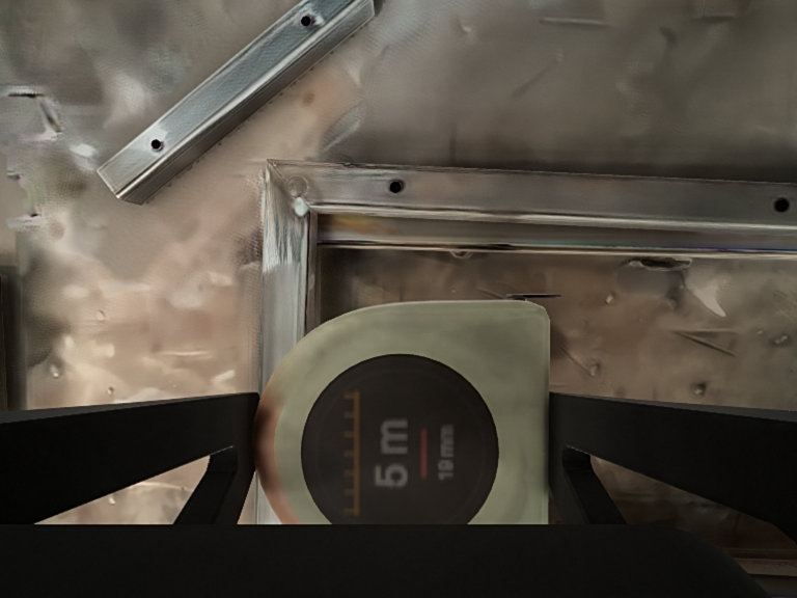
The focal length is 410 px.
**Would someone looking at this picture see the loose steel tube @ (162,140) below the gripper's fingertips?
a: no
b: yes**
a: no

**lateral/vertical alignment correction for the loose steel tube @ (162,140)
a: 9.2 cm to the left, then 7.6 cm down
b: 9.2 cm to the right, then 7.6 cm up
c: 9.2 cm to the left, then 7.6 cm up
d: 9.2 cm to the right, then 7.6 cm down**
c: 9.2 cm to the left, then 7.6 cm up

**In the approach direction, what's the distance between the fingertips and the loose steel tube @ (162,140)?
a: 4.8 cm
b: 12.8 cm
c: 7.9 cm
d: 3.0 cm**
c: 7.9 cm

